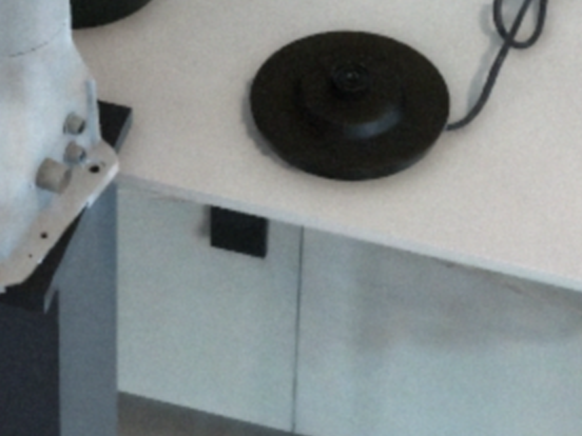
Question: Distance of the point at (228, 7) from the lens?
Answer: Roughly 3.27 m.

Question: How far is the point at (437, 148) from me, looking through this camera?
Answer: Roughly 3.17 m.

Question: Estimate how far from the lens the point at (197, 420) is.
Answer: Roughly 3.98 m.

